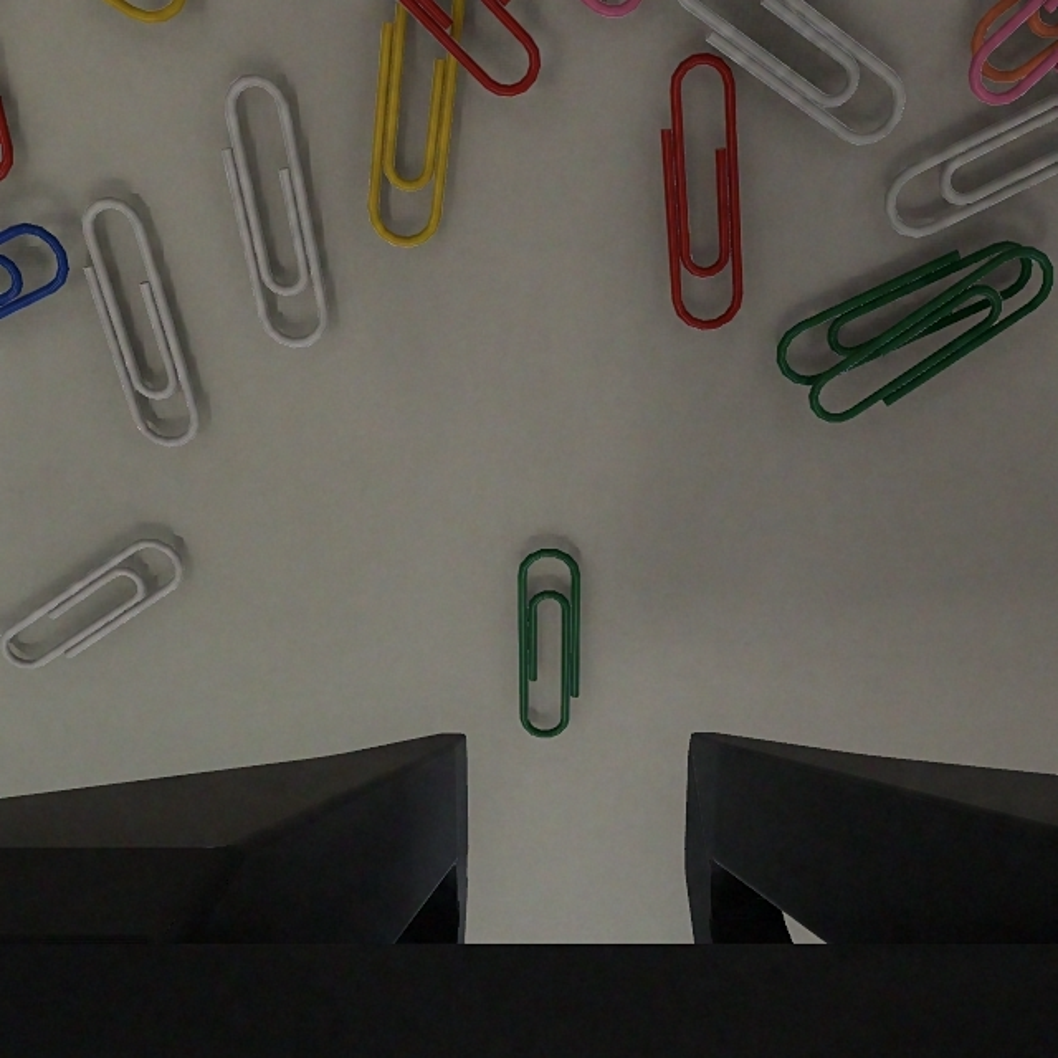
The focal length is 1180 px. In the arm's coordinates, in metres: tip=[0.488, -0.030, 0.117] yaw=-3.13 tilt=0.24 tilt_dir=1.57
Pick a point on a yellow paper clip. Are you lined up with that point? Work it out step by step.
Yellow paper clip: pixel (384, 90)
Spot straight below the gripper: (567, 616)
Gap right in the image ≈ -0.017 m
Gap up in the image ≈ 0.059 m
Image right, in the arm's axes = (cos(yaw), sin(yaw)) = (cos(-3.13), sin(-3.13)) = (-1.000, -0.012)
Image up, in the arm's axes = (-sin(yaw), cos(yaw)) = (0.012, -1.000)
Move = gap right * image right + gap up * image up = -0.017 * (-1.000, -0.012) + 0.059 * (0.012, -1.000) = (0.018, -0.059) m
New position = tip + move = (0.488, -0.030) + (0.018, -0.059) = (0.506, -0.089) m
Distance to move = sqrt(0.018^2 + (-0.059)^2) = 0.062 m
Lined up (within 0.02 m)? 0.062 >= 0.02, so no
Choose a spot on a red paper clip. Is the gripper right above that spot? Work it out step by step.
Red paper clip: pixel (673, 192)
Spot straight below the gripper: (567, 616)
Gap right in the image ≈ 0.011 m
Gap up in the image ≈ 0.050 m
Image right, in the arm's axes = (cos(yaw), sin(yaw)) = (cos(-3.13), sin(-3.13)) = (-1.000, -0.012)
Image up, in the arm's axes = (-sin(yaw), cos(yaw)) = (0.012, -1.000)
Move = gap right * image right + gap up * image up = 0.011 * (-1.000, -0.012) + 0.050 * (0.012, -1.000) = (-0.010, -0.050) m
New position = tip + move = (0.488, -0.030) + (-0.010, -0.050) = (0.478, -0.080) m
Distance to move = sqrt((-0.010)^2 + (-0.050)^2) = 0.051 m
Lined up (within 0.02 m)? 0.051 >= 0.02, so no
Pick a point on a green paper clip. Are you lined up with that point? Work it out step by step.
Green paper clip: pixel (524, 660)
Spot straight below the gripper: (567, 616)
Gap right in the image ≈ -0.005 m
Gap up in the image ≈ -0.006 m
Image right, in the arm's axes = (cos(yaw), sin(yaw)) = (cos(-3.13), sin(-3.13)) = (-1.000, -0.012)
Image up, in the arm's axes = (-sin(yaw), cos(yaw)) = (0.012, -1.000)
Move = gap right * image right + gap up * image up = -0.005 * (-1.000, -0.012) + (-0.006) * (0.012, -1.000) = (0.005, 0.006) m
New position = tip + move = (0.488, -0.030) + (0.005, 0.006) = (0.493, -0.024) m
Distance to move = sqrt(0.005^2 + 0.006^2) = 0.008 m
Lined up (within 0.02 m)? 0.008 < 0.02, so yes
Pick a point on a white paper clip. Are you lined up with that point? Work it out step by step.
White paper clip: pixel (238, 190)
Spot straight below the gripper: (567, 616)
Gap right in the image ≈ -0.032 m
Gap up in the image ≈ 0.050 m
Image right, in the arm's axes = (cos(yaw), sin(yaw)) = (cos(-3.13), sin(-3.13)) = (-1.000, -0.012)
Image up, in the arm's axes = (-sin(yaw), cos(yaw)) = (0.012, -1.000)
Move = gap right * image right + gap up * image up = -0.032 * (-1.000, -0.012) + 0.050 * (0.012, -1.000) = (0.033, -0.050) m
New position = tip + move = (0.488, -0.030) + (0.033, -0.050) = (0.521, -0.080) m
Distance to move = sqrt(0.033^2 + (-0.050)^2) = 0.060 m
Lined up (within 0.02 m)? 0.060 >= 0.02, so no
